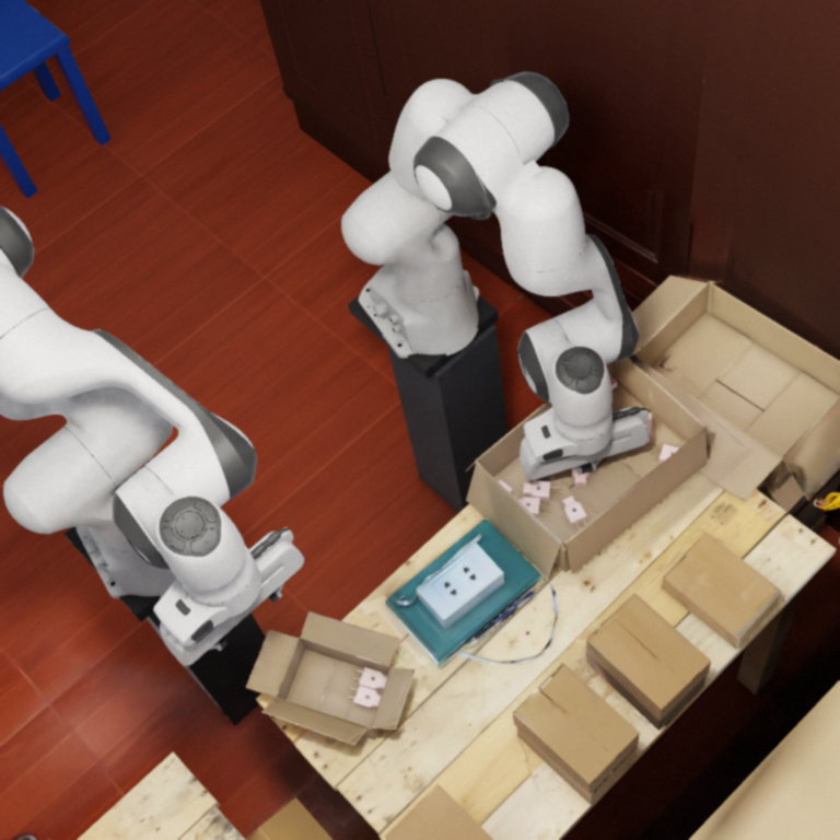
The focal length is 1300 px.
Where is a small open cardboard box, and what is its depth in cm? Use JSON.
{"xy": [329, 662], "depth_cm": 197.6}
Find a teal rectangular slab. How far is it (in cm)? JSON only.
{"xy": [434, 636], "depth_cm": 196.7}
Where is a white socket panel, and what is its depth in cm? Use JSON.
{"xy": [452, 583], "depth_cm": 196.5}
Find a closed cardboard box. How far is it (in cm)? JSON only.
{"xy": [582, 724], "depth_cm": 178.2}
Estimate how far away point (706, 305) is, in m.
2.30
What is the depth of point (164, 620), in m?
1.55
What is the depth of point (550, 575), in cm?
201.1
